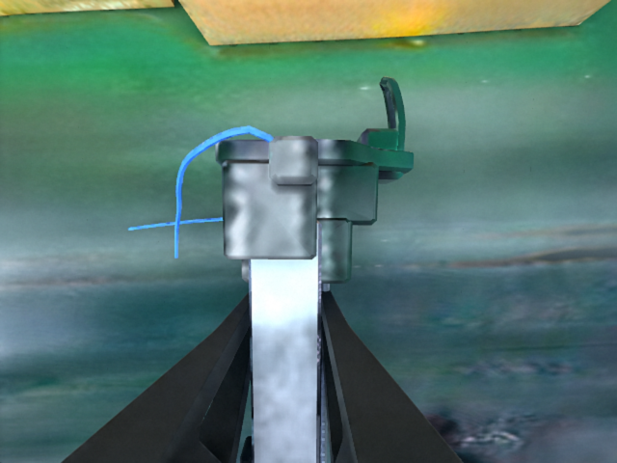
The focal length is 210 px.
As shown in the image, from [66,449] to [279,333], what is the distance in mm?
270

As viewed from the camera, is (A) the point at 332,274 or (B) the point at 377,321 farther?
(B) the point at 377,321

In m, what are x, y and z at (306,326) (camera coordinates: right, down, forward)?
(-0.001, 0.037, 0.083)

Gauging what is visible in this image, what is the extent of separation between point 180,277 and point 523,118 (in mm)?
301

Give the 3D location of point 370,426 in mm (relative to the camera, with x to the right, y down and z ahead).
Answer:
(13, 40, 44)

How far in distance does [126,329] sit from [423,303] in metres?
0.25

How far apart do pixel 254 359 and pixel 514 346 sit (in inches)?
8.98

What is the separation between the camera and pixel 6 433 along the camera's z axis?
0.18 m

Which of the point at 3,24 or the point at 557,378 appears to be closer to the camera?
the point at 3,24

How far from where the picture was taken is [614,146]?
172mm

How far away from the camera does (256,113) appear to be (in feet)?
0.54

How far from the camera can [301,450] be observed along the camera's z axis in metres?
0.09

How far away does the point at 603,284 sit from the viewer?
7.14 inches

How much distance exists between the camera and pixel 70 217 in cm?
17.0

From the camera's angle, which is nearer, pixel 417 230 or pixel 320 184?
pixel 320 184

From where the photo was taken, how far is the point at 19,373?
0.18 m

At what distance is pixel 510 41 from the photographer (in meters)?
0.16
